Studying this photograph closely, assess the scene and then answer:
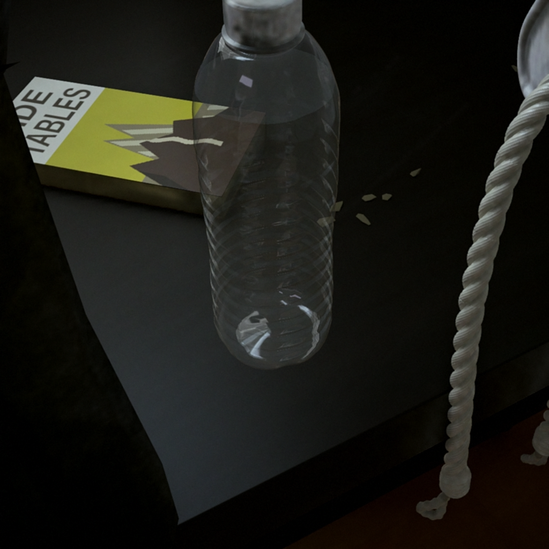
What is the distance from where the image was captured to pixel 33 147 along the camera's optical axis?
0.528m

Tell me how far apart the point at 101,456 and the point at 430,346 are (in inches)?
9.27

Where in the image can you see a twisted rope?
(466, 336)

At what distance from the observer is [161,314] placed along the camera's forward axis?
45.0 centimetres

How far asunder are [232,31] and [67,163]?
0.245 m

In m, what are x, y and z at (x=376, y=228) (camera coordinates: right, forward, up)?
(0.062, 0.495, 0.028)

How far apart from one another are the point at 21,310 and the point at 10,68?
49.6cm

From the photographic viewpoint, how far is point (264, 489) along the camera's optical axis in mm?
379

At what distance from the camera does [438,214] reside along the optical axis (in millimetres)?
503

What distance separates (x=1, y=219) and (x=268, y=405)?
0.832 ft

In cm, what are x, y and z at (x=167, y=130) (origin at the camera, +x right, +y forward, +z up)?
(-7.1, 53.8, 9.5)

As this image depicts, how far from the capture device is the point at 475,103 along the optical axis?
58.5 cm

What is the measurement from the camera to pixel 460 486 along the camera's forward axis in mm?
444

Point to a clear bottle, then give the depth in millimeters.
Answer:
(262, 143), 312 millimeters

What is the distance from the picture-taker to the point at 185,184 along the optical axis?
1.636ft

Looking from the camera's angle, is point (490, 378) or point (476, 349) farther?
point (490, 378)

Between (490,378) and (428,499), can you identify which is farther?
(428,499)

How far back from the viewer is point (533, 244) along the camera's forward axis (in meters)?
0.482

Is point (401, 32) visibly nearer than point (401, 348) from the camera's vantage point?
No
